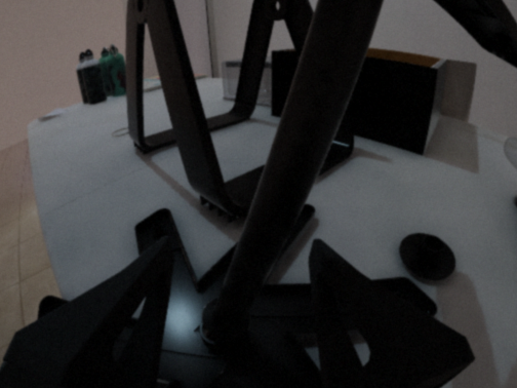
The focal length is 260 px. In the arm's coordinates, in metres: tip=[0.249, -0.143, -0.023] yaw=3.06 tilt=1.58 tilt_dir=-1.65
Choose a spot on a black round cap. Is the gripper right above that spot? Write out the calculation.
Black round cap: pixel (425, 255)
Spot straight below the gripper: (248, 319)
Offset right in the image: about 0.131 m
Offset up in the image: about 0.027 m
Image right, in the arm's axes = (cos(yaw), sin(yaw)) = (cos(3.06), sin(3.06)) = (-0.997, 0.082)
Image up, in the arm's axes = (-sin(yaw), cos(yaw)) = (-0.082, -0.997)
Move = offset right * image right + offset up * image up = 0.131 * (-0.997, 0.082) + 0.027 * (-0.082, -0.997) = (-0.133, -0.016) m
Goal = tip + move = (0.249, -0.143) + (-0.133, -0.016) = (0.116, -0.159) m
Length of the move = sqrt((-0.133)^2 + (-0.016)^2) = 0.134 m
Lined up (within 0.02 m)? 0.134 >= 0.02, so no
